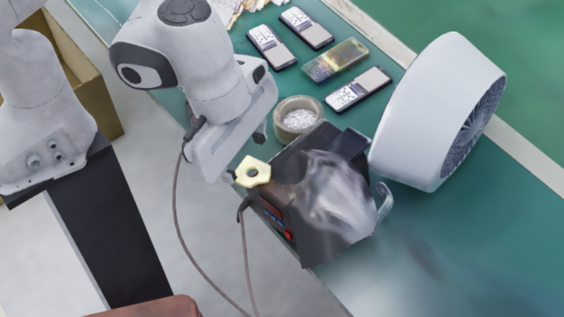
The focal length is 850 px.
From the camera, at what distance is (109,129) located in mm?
2549

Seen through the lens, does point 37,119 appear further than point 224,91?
Yes

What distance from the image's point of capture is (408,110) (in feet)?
4.157

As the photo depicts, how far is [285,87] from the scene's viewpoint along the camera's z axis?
1.597 meters

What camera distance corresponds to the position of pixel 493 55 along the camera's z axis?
159.9cm

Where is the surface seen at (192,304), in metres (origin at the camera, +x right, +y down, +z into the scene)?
(-0.176, 0.288, 1.685)

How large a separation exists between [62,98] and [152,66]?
0.359 meters

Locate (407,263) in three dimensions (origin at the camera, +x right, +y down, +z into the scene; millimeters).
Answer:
(196, 164, 1332)

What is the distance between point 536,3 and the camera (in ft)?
5.492

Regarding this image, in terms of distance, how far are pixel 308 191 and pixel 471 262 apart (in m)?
0.277

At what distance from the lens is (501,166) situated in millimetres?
1429

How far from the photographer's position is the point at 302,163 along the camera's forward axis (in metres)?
1.349

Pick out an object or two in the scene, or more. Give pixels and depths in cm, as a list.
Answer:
- yellow sponge (264,169): 134.5 cm
- phone assembly (352,92): 155.7 cm
- grey desk fan (425,105): 126.0 cm
- black soldering station (272,194): 132.4 cm

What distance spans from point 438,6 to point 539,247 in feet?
1.916

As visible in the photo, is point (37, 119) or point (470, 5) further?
point (470, 5)

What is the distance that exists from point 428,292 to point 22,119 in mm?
729

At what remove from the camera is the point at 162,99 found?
1.613 metres
